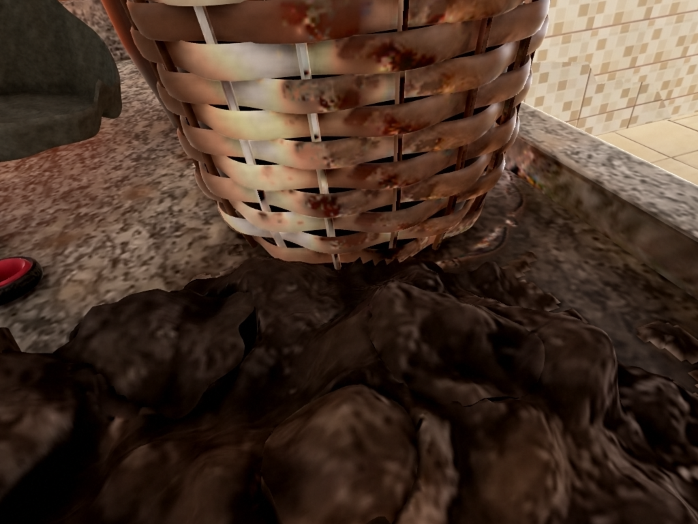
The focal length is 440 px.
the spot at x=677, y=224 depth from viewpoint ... 179 mm
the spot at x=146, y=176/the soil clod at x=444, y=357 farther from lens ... the spot at x=146, y=176
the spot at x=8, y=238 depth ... 253 mm
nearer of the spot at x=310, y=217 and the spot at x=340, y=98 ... the spot at x=340, y=98
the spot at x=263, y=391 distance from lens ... 129 mm
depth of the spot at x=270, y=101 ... 146 mm
